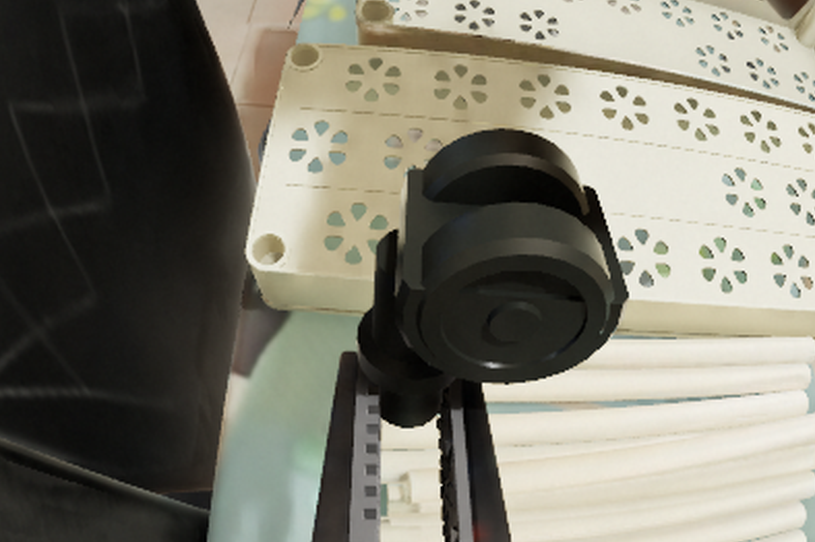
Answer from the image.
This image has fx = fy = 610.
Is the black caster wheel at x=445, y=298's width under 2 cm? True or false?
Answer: false
